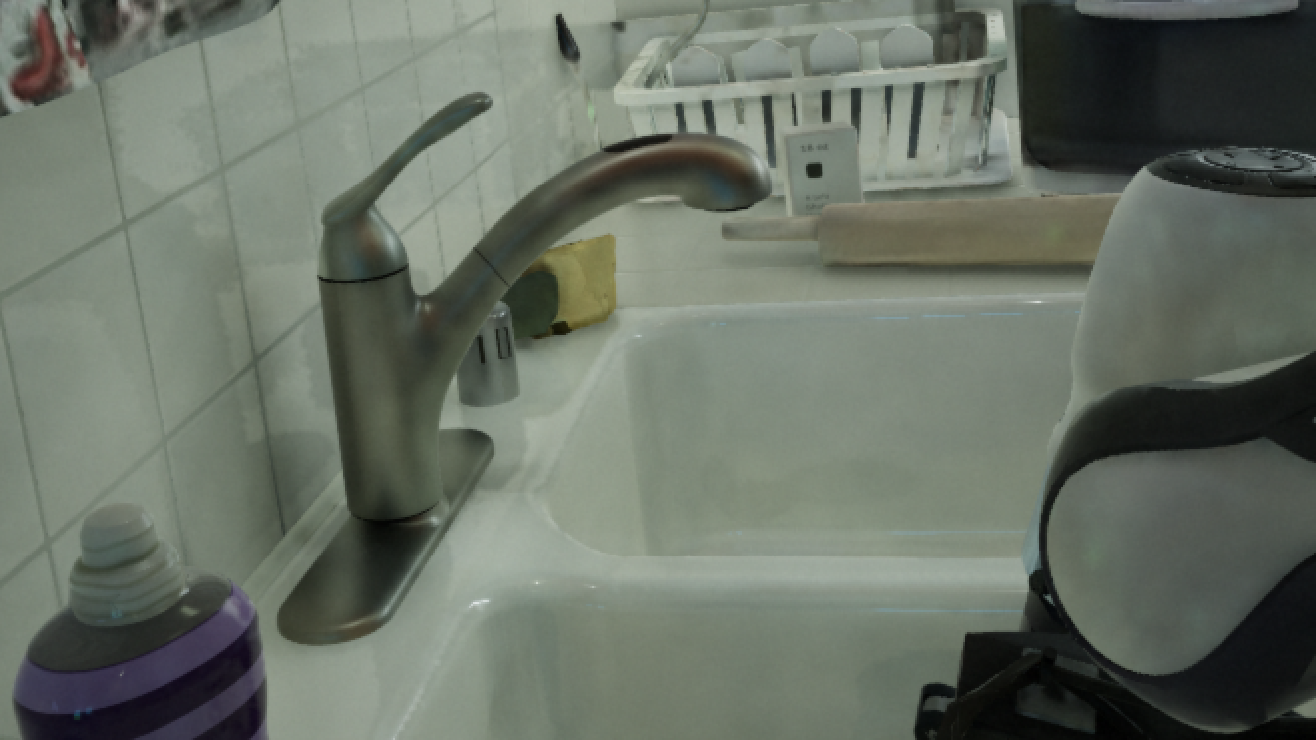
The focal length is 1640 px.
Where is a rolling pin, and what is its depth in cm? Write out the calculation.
Pixel: (948, 232)
Endpoints: (921, 201), (924, 265)
Span in pixels = √((924 − 921)² + (265 − 201)²) = 64 px
Physical span ≈ 5.1 cm
Distance from the camera = focal length × physical span ÷ span in pixels = 1640 × 5.1 ÷ 64 = 130.7 cm
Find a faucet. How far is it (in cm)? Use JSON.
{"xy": [367, 244], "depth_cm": 89.1}
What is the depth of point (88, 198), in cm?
75.3
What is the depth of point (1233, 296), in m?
0.538
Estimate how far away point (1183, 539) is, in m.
0.445
